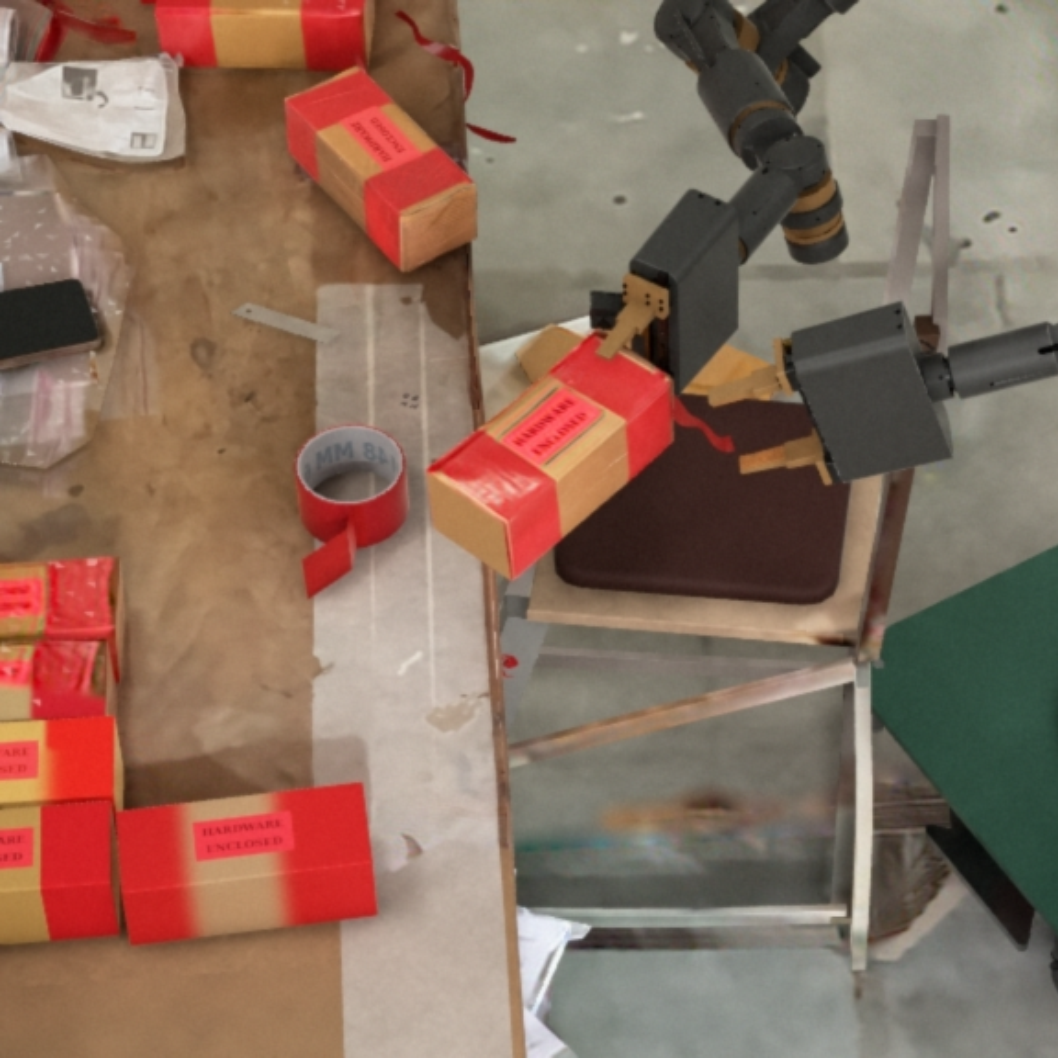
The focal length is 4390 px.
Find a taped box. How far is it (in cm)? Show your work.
Position in the image: (551, 449)
Endpoints: (468, 551), (674, 382)
Size in the image = √((674 − 468)² + (551 − 382)²) = 266 px
Actual size ≈ 20.2 cm
Depth = focal length × actual size ÷ size in the image = 4390 × 20.2 ÷ 266 = 333.4 cm
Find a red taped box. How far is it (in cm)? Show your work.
Position in the image: (360, 131)
Endpoints: (309, 88), (453, 245)
Size in the image = √((453 − 309)² + (245 − 88)²) = 213 px
Actual size ≈ 19.6 cm
Depth = focal length × actual size ÷ size in the image = 4390 × 19.6 ÷ 213 = 404.0 cm
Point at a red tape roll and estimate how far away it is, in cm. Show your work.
Position in the image: (318, 465)
Endpoints: (299, 513), (409, 504)
Size in the image = √((409 − 299)² + (513 − 504)²) = 110 px
Actual size ≈ 8.9 cm
Depth = focal length × actual size ÷ size in the image = 4390 × 8.9 ÷ 110 = 355.2 cm
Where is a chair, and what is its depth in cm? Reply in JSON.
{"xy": [866, 592], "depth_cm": 391.2}
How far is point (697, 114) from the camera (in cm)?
507.4
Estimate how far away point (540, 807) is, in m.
4.396
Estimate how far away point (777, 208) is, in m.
3.487
